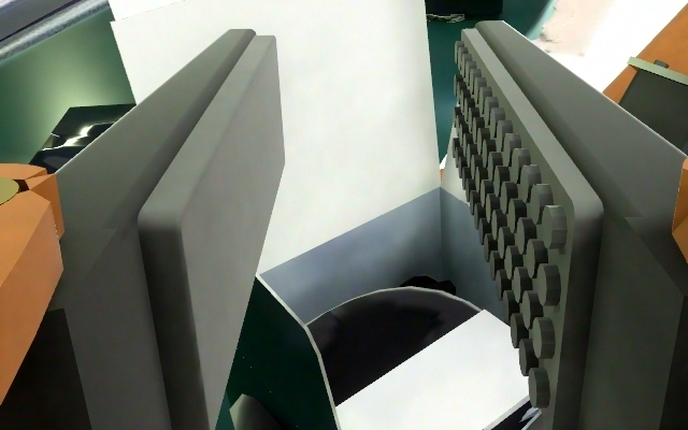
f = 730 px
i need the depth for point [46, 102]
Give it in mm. 547 millimeters
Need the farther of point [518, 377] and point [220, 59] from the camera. point [518, 377]
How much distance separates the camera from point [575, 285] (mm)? 52 millimeters
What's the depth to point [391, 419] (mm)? 144 millimeters
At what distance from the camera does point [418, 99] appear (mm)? 183 millimeters
